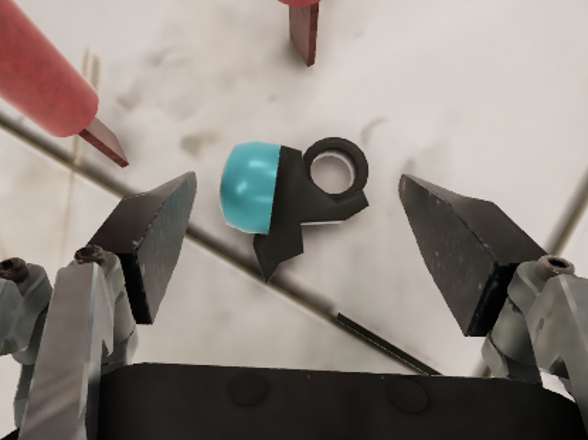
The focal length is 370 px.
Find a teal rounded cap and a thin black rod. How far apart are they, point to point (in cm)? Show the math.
Teal rounded cap: at (279, 188), depth ~ 13.2 cm
Thin black rod: at (356, 328), depth ~ 14.1 cm
Offset in the image plane ~ 6.0 cm
Depth offset = 14.1 - 13.2 = 0.9 cm
Distance = sqrt(offset in the image plane**2 + depth offset**2) = sqrt(6.0**2 + 0.9**2) = 6.1 cm
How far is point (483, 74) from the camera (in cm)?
14.8
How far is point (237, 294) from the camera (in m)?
0.147
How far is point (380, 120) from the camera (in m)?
0.149
